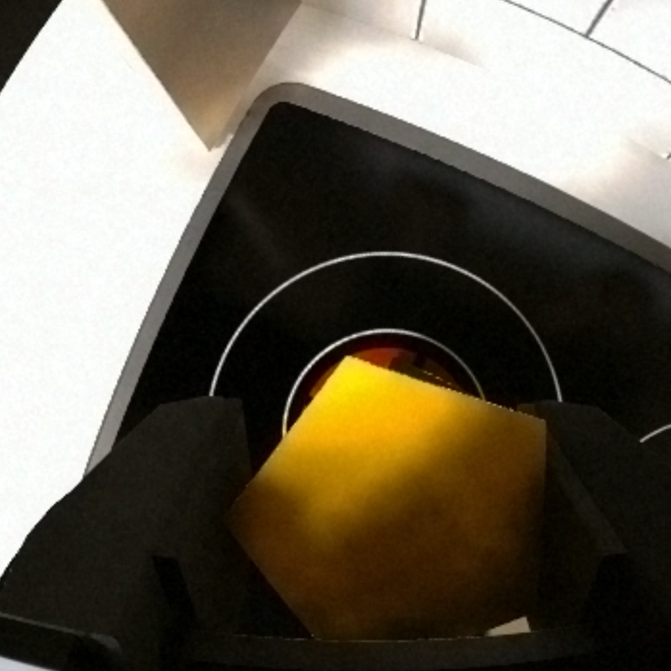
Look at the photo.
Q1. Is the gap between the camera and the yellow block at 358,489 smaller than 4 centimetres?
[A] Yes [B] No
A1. B

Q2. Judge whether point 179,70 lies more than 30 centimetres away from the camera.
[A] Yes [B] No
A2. B

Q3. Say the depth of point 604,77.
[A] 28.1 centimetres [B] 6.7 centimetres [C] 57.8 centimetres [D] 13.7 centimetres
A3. D

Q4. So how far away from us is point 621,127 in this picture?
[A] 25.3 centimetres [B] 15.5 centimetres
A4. B

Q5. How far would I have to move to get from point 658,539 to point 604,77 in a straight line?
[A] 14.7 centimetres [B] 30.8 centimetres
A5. A

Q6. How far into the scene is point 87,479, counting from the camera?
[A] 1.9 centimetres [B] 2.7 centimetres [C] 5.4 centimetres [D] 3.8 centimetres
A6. C

